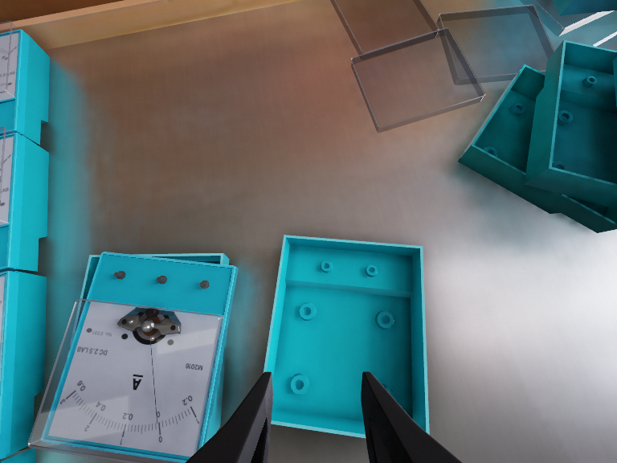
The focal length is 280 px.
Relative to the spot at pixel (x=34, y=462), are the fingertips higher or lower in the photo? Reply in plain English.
The fingertips are higher in the photo.
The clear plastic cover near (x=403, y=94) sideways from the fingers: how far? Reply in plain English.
Looks like 8.0 cm right.
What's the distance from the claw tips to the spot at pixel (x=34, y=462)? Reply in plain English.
I'd put it at 21.6 cm.
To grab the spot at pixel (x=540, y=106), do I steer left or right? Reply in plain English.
My answer: right.
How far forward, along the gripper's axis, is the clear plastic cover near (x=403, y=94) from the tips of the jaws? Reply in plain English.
Looks like 18.2 cm.
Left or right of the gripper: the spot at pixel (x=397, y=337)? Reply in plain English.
Right, I think.
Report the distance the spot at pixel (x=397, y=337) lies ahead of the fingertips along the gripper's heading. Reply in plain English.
7.2 cm forward.
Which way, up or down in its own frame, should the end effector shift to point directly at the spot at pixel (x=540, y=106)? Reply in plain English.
In the gripper's frame, the vertical direction toward the spot at pixel (x=540, y=106) is up.
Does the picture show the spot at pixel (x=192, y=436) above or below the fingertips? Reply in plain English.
In the picture, the spot at pixel (x=192, y=436) is below the fingertips.
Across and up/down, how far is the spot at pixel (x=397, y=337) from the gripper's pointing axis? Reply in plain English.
The gripper should go 5.7 cm right and 3.5 cm down.
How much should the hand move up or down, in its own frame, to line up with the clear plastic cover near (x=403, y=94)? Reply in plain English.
Move 13.1 cm up.
